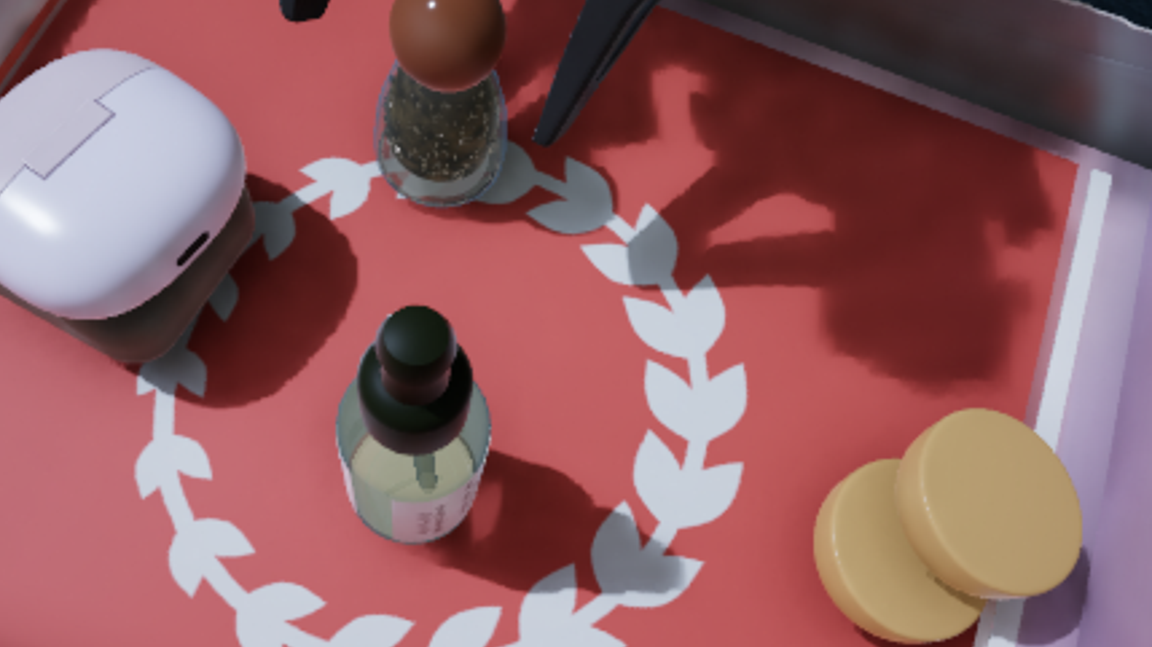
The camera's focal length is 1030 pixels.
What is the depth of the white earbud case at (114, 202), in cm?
19.4
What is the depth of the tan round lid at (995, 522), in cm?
19.3
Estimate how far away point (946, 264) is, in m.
0.256
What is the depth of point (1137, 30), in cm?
23.8
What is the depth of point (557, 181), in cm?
25.2
